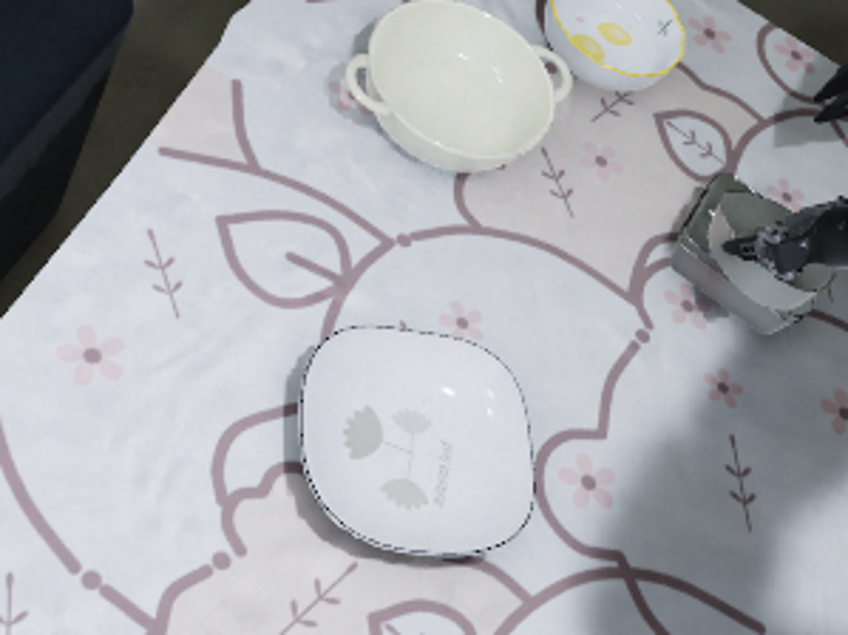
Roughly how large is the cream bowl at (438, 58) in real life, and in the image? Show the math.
True size ≈ 17.3 cm
Opposite edges: (371, 34), (541, 139)
Size in the image = √((541 − 371)² + (139 − 34)²) = 200 px
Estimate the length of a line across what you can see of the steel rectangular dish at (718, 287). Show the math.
True size ≈ 11.5 cm
Opposite edges: (672, 253), (782, 326)
Size in the image = √((782 − 672)² + (326 − 253)²) = 132 px
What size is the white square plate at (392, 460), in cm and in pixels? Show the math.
True size ≈ 18.0 cm
Opposite edges: (301, 440), (529, 440)
Size in the image = 529 − 301 = 228 px
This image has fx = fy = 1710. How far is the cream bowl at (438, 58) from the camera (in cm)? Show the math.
Depth = focal length × true size / size in the image = 1710 × 17.3 / 200 = 147.9 cm
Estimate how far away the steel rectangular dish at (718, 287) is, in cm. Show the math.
Depth = focal length × true size / size in the image = 1710 × 11.5 / 132 = 149.0 cm
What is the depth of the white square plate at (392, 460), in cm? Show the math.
Depth = focal length × true size / size in the image = 1710 × 18.0 / 228 = 135.0 cm
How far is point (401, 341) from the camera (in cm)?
132.1
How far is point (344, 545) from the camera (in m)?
1.227
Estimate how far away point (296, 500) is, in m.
1.233
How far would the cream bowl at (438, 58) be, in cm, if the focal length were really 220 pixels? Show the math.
Depth = focal length × true size / size in the image = 220 × 17.3 / 200 = 19.0 cm
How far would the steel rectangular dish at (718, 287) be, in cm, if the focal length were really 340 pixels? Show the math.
Depth = focal length × true size / size in the image = 340 × 11.5 / 132 = 29.6 cm
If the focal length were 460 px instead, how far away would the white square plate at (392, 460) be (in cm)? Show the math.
Depth = focal length × true size / size in the image = 460 × 18.0 / 228 = 36.3 cm
